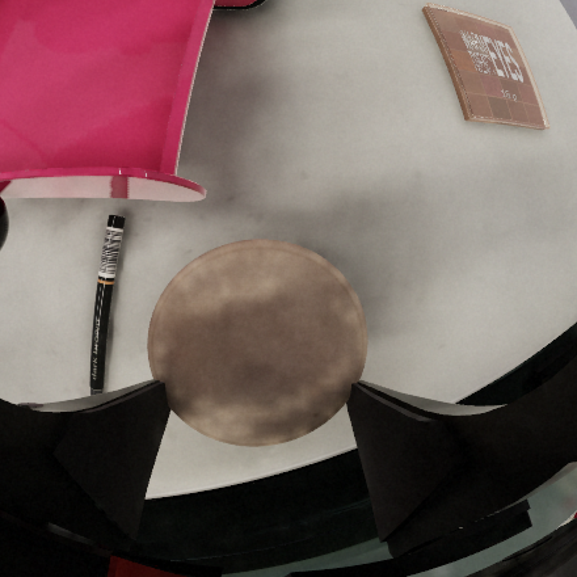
What is the forward (approach-axis) distance from the jaw tips to the long dark makeup pencil at pixel column 96, row 378? In cm, please. Just the number.
2.9
How far are the pincers' tips from the brown pink eyeshadow palette at pixel column 501, row 71? In cm, please. Just the number.
28.7
What lateral offset separates the long dark makeup pencil at pixel column 96, row 378 from the gripper's fingertips? In cm, please. Just the number. Positive means right.
-10.8
